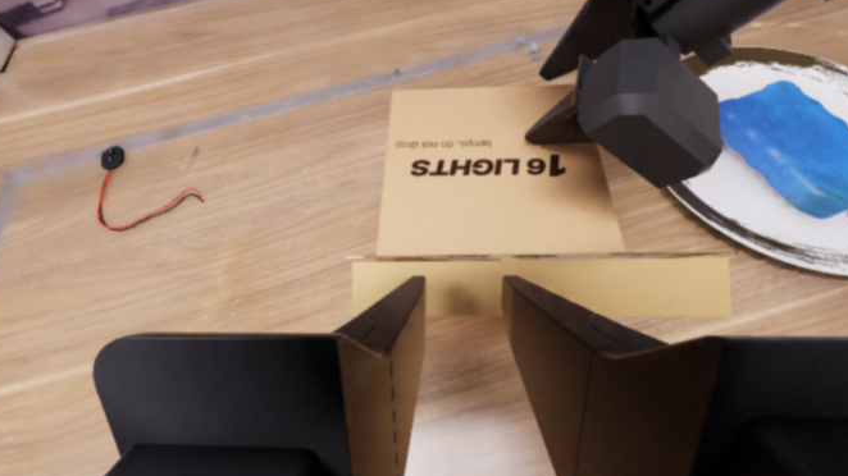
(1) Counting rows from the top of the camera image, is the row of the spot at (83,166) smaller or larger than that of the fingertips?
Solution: smaller
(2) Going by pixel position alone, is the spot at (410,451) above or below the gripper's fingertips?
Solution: below
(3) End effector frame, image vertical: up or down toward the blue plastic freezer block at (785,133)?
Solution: up
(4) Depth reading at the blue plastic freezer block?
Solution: about 12.1 in
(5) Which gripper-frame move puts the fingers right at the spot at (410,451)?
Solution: left: 0.9 in, then down: 6.7 in, then forward: 3.4 in
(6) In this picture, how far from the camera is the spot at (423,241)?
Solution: about 8.7 in
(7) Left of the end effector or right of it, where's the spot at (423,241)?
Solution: left
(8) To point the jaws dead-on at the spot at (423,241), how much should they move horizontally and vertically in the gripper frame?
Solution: left: 0.6 in, then down: 0.8 in
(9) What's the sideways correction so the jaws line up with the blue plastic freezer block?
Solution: right: 11.9 in
